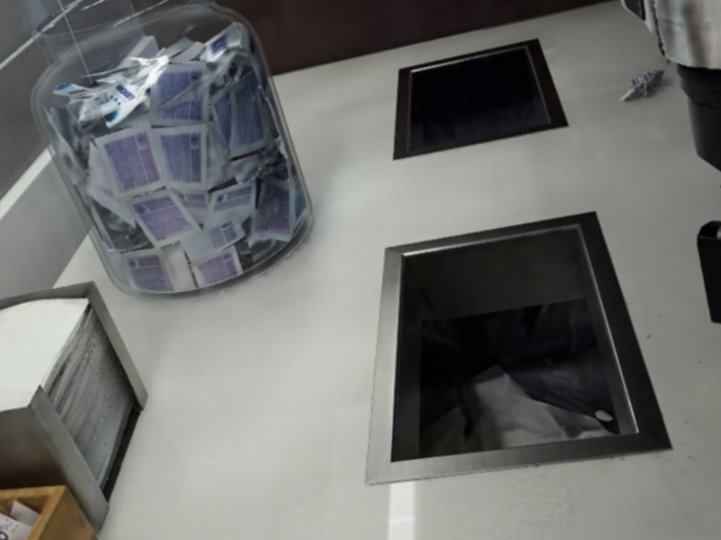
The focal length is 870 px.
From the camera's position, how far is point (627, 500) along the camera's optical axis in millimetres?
494

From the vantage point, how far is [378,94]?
1.13 meters

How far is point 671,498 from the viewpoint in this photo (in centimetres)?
48.8

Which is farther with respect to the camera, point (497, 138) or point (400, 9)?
point (400, 9)

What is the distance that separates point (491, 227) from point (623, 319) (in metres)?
0.19

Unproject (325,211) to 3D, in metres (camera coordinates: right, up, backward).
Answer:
(-0.036, 0.059, -0.887)

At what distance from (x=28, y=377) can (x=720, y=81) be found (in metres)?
0.44

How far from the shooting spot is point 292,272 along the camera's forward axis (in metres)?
0.80

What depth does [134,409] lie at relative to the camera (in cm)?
67.3

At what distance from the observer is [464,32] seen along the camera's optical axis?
1242 millimetres

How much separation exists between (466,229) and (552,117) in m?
0.23

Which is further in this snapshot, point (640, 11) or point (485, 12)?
point (485, 12)

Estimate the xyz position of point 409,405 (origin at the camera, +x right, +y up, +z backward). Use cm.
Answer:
(3.7, -10.4, -66.8)

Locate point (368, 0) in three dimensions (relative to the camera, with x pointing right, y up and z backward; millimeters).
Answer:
(11, 379, -1228)

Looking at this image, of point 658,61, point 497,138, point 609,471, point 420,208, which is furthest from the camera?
point 658,61

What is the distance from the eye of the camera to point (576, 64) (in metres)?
1.05

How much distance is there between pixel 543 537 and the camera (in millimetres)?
486

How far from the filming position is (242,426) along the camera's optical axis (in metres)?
0.63

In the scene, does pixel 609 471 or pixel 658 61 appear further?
pixel 658 61

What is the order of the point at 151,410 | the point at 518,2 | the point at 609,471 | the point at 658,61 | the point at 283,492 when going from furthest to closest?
the point at 518,2, the point at 658,61, the point at 151,410, the point at 283,492, the point at 609,471

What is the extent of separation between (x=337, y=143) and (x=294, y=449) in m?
0.51

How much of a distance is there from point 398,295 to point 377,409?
138 mm

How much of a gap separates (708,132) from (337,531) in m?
0.31
